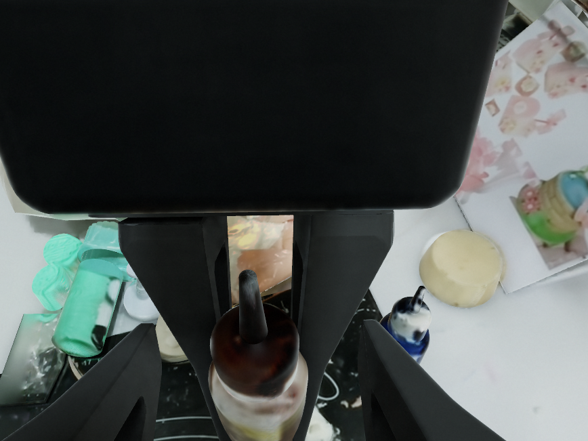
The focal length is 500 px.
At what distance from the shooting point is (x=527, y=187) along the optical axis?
44.2 centimetres

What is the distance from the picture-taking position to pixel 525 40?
0.49 m

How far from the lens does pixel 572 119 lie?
44.0cm

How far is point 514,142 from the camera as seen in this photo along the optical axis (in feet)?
1.52

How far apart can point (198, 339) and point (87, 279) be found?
0.28 metres

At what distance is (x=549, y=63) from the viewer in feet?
1.53

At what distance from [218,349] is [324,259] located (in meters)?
0.03

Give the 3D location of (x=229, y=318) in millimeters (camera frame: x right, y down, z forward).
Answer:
(-15, 22, 113)

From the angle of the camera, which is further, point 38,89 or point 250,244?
point 250,244

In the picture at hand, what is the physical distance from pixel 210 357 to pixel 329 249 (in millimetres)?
44

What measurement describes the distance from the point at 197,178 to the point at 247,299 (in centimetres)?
5.5

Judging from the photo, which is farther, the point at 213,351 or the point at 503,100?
the point at 503,100

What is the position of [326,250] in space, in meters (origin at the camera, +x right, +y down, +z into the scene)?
(0.007, 0.007, 0.116)

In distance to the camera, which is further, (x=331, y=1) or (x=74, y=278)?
(x=74, y=278)

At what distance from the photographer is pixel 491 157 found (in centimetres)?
47.4

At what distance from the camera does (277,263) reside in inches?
15.68

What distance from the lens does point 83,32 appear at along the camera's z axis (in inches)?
1.38
